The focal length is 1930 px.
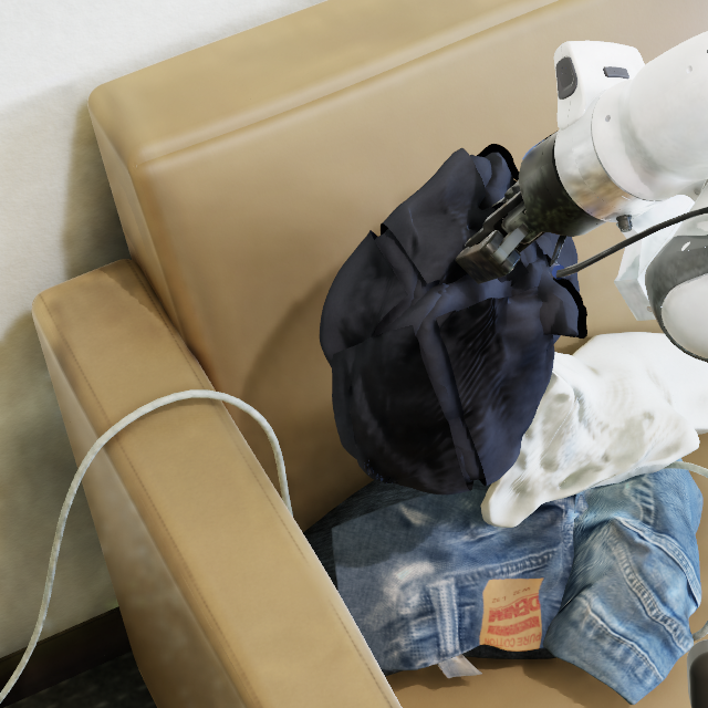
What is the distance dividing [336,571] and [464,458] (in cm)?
26.5

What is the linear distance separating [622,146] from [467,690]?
2.024ft

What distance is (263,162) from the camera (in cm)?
164.6

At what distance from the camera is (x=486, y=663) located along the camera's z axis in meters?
1.74

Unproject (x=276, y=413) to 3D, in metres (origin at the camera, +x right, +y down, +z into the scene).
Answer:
(-0.071, 0.054, 1.751)

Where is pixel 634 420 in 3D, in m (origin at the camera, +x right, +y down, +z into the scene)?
(0.251, 0.060, 1.727)

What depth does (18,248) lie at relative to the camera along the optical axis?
180.2 cm

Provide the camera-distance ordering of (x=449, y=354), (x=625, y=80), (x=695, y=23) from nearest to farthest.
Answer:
(x=625, y=80)
(x=449, y=354)
(x=695, y=23)

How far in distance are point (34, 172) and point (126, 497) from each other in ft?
1.06

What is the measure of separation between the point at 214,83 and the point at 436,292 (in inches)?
12.87

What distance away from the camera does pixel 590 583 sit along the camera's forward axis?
166.5 centimetres

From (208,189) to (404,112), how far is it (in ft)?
0.61

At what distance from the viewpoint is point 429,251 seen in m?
1.48

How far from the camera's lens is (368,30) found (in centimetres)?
169.4

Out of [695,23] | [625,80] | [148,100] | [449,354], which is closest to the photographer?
[625,80]

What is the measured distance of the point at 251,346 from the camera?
1.71 metres

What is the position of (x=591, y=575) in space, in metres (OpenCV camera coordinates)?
(0.206, 0.192, 1.675)

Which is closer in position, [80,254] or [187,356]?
[187,356]

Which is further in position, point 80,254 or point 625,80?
point 80,254

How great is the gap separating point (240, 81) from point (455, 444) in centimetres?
39.0

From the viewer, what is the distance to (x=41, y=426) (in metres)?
1.98

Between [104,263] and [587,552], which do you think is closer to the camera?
[587,552]

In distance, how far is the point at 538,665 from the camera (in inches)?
68.09
